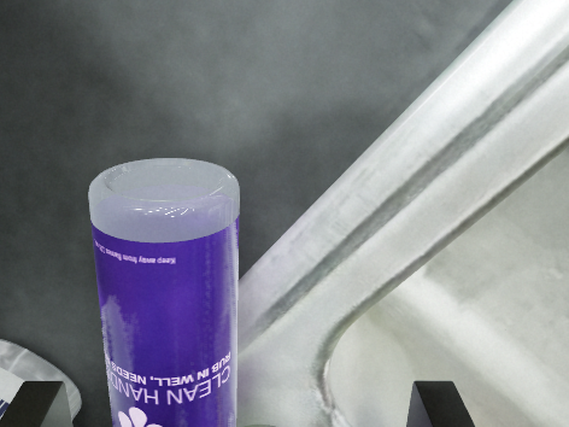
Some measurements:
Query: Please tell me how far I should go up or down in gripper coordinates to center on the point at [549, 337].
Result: Down by 138 mm.
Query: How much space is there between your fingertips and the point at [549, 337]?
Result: 304 mm.
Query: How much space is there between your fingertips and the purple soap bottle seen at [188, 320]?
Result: 55 mm.
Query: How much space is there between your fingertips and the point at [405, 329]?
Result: 235 mm.
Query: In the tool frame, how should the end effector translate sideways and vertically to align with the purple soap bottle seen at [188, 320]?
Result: Left by 18 mm / down by 18 mm.
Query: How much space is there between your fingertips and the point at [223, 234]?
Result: 59 mm.
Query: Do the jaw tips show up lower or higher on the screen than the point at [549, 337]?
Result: Lower.
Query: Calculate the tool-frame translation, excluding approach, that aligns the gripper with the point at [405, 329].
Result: Right by 95 mm / down by 122 mm.
